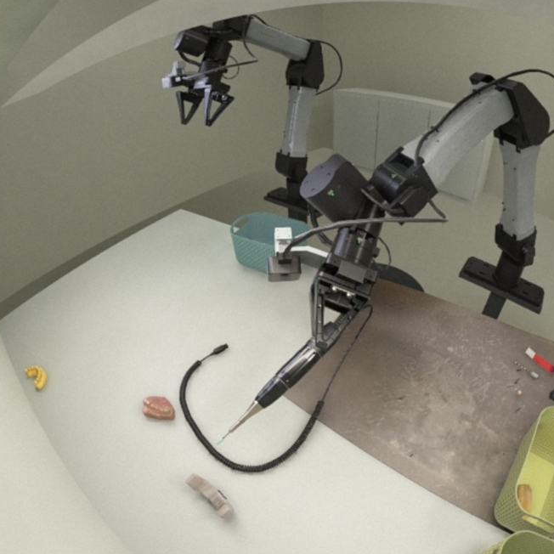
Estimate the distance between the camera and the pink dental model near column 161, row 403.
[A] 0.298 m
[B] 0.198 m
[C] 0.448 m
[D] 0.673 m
C
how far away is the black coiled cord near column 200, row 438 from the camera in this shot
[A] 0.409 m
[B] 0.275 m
A
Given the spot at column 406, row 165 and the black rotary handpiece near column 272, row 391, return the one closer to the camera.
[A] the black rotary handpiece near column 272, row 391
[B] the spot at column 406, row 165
A
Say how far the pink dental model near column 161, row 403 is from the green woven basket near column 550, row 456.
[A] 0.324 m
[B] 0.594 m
B
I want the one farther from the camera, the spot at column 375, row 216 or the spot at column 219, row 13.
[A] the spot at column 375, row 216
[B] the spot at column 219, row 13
A
